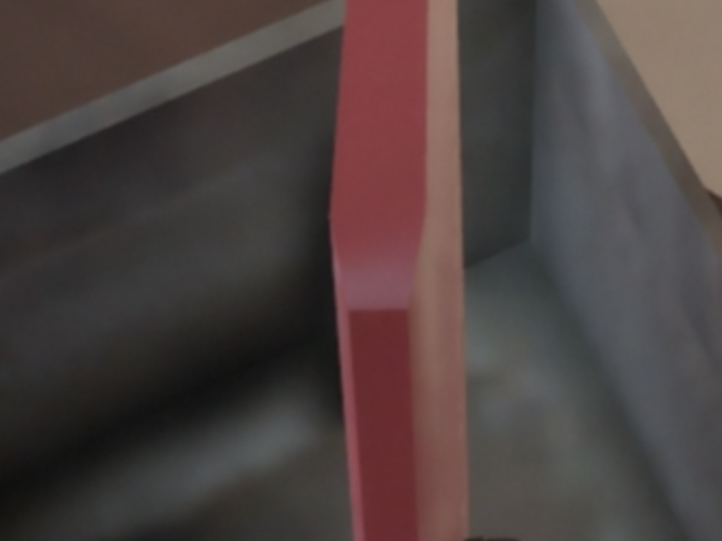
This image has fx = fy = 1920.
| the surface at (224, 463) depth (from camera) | 23.8cm |
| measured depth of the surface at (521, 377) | 24.0cm |
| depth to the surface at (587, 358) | 24.0cm |
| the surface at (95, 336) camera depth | 21.5cm |
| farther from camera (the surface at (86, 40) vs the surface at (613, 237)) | the surface at (86, 40) |
